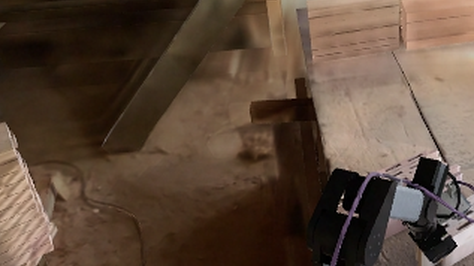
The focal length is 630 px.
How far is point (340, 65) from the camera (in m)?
2.18
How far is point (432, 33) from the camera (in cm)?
222.1
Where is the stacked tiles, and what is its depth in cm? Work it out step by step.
Position in the image: (341, 18)
Edge pixels: (309, 31), (399, 19)
Apparent span = √((399 - 309)² + (31 - 19)²) = 91 px
Real span ≈ 31.8 cm
Distance = focal length × real span / apparent span = 630 × 31.8 / 91 = 220.2 cm
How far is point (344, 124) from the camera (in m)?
1.85
